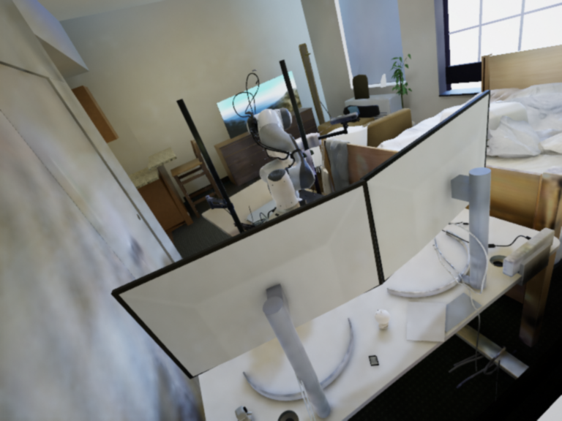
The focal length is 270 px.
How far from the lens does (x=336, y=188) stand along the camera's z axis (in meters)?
2.282

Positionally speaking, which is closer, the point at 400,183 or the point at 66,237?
the point at 400,183

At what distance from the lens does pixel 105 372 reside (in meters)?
0.827

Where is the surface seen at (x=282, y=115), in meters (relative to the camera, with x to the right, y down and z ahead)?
(0.009, -0.443, 1.259)

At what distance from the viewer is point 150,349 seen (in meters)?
1.190

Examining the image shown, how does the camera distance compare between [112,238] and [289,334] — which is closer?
[289,334]

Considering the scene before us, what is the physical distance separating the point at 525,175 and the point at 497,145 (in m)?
0.837

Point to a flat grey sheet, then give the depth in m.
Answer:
(466, 308), 0.862 m

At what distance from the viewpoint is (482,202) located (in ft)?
2.420

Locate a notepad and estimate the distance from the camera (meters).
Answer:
(430, 316), 0.874 meters

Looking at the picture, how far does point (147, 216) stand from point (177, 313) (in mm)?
2087

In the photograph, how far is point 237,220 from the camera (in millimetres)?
1648

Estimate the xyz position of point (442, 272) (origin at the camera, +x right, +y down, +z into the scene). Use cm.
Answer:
(60.2, 23.4, 100.5)

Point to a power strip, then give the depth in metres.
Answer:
[530,253], 0.896 metres

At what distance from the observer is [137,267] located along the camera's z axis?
1.577 metres

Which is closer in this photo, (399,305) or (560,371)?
(399,305)

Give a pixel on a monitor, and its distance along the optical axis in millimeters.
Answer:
[209, 288], 609 millimeters

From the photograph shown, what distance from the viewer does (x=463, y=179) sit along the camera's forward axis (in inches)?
30.15

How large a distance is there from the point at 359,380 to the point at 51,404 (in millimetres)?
767

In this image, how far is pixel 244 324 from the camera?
2.223 feet

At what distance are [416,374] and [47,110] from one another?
98.82 inches
